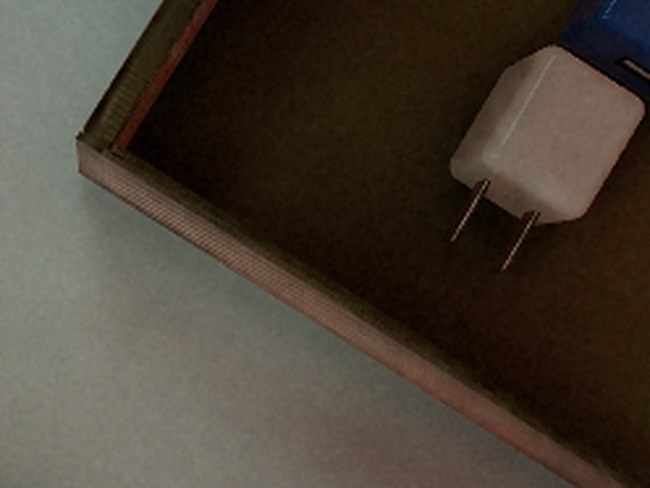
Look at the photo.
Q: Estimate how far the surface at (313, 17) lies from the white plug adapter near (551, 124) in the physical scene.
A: 5.8 cm
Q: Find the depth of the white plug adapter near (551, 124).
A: 22.1 cm
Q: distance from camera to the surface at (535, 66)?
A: 22.3 cm
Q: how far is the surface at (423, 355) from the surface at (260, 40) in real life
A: 8.9 cm
